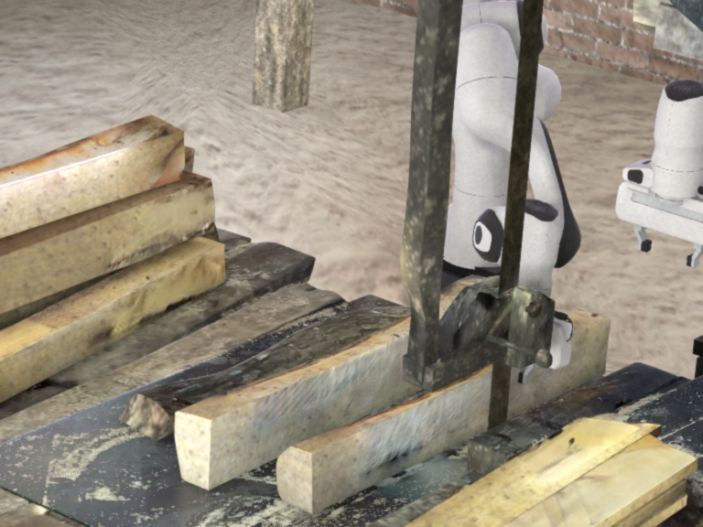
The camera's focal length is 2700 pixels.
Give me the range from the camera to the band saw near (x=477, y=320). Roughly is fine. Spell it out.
Four hundred nineteen centimetres.

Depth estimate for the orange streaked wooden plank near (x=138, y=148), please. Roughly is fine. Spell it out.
Four hundred seventy-eight centimetres.

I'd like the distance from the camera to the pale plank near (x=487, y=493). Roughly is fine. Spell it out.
Three hundred ninety-four centimetres.

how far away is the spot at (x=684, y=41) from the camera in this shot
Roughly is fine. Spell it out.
Four hundred twenty-seven centimetres.

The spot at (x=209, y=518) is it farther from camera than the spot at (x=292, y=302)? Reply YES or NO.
NO.

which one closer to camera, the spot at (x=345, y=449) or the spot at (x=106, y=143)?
The spot at (x=345, y=449).

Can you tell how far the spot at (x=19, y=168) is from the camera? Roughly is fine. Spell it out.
Four hundred sixty-nine centimetres.

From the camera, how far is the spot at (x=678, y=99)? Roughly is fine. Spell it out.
Four hundred twenty-nine centimetres.

